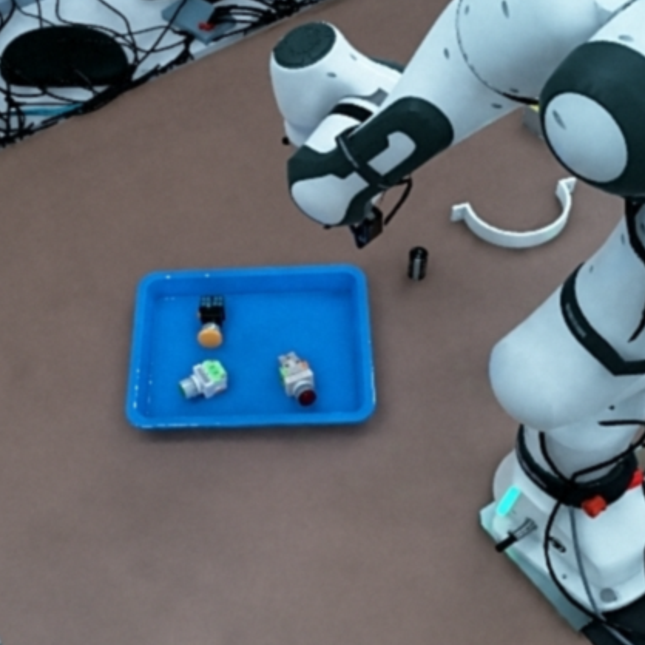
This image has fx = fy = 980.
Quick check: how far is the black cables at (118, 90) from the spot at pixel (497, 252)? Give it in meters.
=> 0.72m.
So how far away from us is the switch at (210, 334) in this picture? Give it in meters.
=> 1.37m.
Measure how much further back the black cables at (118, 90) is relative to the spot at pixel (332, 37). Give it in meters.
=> 0.69m.
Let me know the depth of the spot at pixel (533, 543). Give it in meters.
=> 1.19m.
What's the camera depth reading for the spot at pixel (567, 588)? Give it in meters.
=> 1.16m.
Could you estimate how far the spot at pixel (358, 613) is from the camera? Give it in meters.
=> 1.17m.
